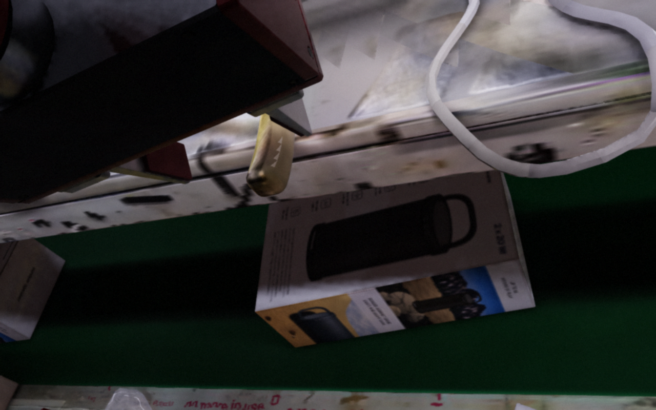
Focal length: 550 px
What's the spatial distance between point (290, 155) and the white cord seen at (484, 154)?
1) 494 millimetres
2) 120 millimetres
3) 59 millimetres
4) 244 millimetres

2

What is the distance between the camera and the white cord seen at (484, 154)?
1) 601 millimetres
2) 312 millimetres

2

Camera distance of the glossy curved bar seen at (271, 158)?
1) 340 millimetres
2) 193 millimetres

1

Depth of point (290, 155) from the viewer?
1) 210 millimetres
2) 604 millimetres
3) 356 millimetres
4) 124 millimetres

3

